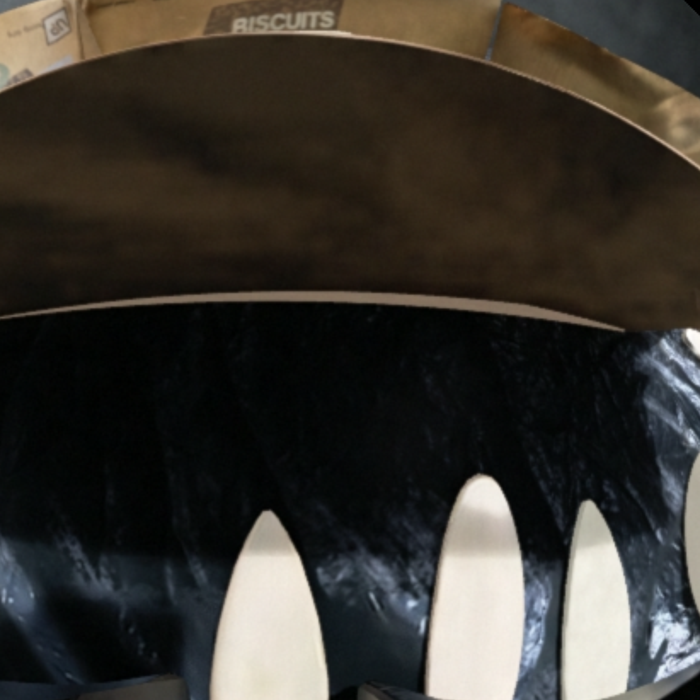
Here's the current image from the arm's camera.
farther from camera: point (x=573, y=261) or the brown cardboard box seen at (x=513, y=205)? point (x=573, y=261)
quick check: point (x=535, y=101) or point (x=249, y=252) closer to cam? point (x=535, y=101)
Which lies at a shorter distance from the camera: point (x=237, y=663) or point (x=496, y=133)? point (x=496, y=133)
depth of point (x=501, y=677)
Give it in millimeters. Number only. 75
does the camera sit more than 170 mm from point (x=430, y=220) no
